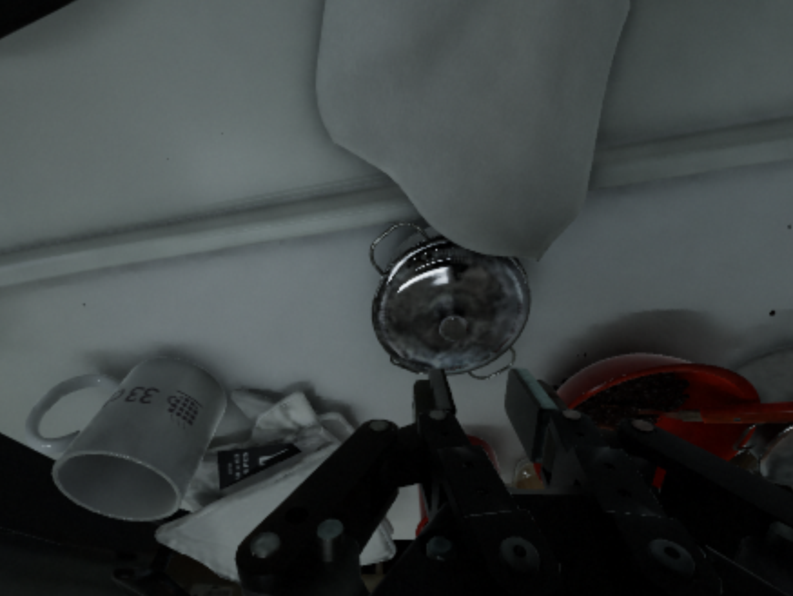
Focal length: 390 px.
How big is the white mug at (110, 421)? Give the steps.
Actual size ≈ 12.3 cm
Edge pixels: (46, 392), (199, 463)
Apparent size = √((199 - 46)² + (463 - 392)²) = 169 px
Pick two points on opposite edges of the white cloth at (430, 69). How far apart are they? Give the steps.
Actual size ≈ 13.9 cm
Edge pixels: (317, 56), (603, 90)
Apparent size = √((603 - 317)² + (90 - 56)²) = 288 px
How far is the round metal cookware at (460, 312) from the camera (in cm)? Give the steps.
Actual size ≈ 9.5 cm
Edge pixels: (377, 289), (520, 329)
Apparent size = √((520 - 377)² + (329 - 289)²) = 148 px
Distance from the camera = focal length × actual size / apparent size = 390 × 9.5 / 148 = 25.0 cm
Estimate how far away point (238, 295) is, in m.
0.285
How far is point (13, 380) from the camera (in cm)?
33.5
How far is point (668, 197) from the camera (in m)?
0.244
